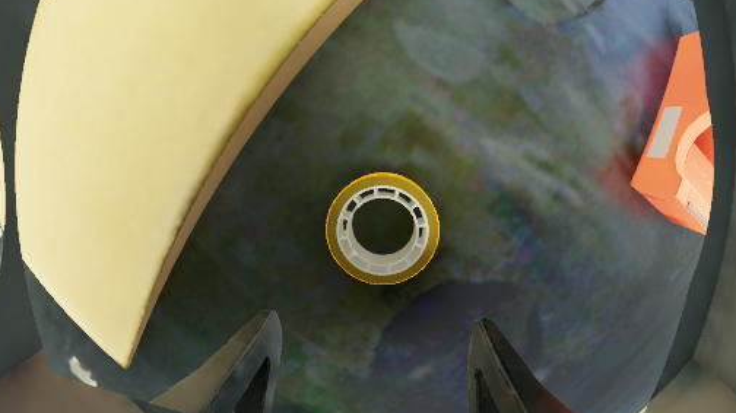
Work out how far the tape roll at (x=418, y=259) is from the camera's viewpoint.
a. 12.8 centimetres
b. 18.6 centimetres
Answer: a
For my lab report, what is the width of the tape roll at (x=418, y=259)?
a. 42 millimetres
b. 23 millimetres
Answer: a
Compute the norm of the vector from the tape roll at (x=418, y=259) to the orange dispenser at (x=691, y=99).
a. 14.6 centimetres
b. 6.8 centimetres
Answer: a
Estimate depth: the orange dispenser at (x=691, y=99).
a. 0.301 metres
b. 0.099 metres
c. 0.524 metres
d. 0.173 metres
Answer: b
